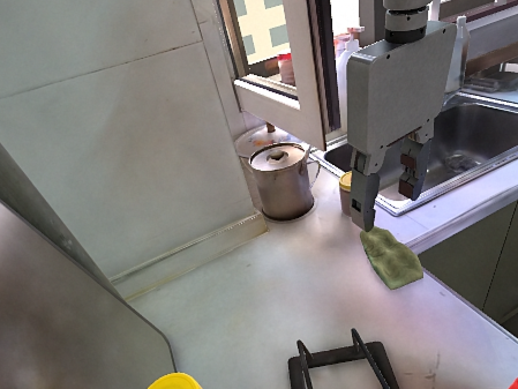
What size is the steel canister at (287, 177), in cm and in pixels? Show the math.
Physical span ≈ 19.1 cm
Edges: (278, 143), (299, 217)
Span in the image = √((299 - 278)² + (217 - 143)²) = 77 px
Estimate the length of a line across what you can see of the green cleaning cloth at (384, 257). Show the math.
Physical span ≈ 7.5 cm
Edges: (371, 264), (407, 246)
Span in the image = √((407 - 371)² + (264 - 246)²) = 40 px
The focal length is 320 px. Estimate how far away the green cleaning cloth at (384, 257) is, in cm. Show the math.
Depth = focal length · physical span / span in the image = 320 · 7.5 / 40 = 60.0 cm
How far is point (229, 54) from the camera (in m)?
0.891
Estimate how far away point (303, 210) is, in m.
0.767
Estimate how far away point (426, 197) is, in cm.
72.3
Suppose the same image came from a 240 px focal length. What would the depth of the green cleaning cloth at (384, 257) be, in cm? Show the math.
Depth = focal length · physical span / span in the image = 240 · 7.5 / 40 = 45.0 cm
